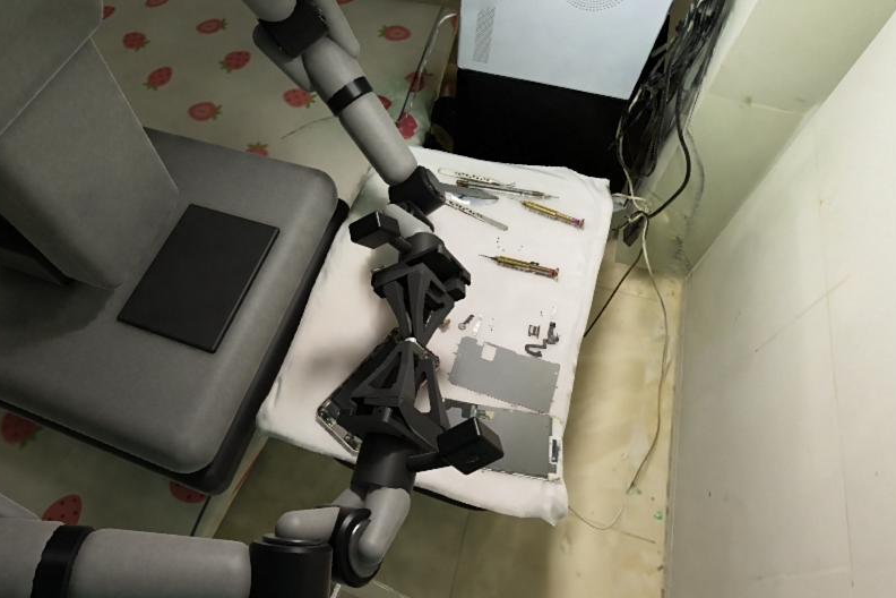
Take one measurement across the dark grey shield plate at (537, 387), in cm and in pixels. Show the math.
Real span ≈ 12.9 cm
Edge pixels: (454, 360), (555, 391)
Apparent span = sqrt((555 - 454)^2 + (391 - 360)^2) = 106 px
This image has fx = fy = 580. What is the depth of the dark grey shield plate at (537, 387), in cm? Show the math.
Depth = focal length * real span / apparent span = 580 * 12.9 / 106 = 70.6 cm
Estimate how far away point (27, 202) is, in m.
0.57
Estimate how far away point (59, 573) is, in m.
0.40
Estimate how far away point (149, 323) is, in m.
0.75
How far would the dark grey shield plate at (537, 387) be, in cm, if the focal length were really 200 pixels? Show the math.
Depth = focal length * real span / apparent span = 200 * 12.9 / 106 = 24.3 cm
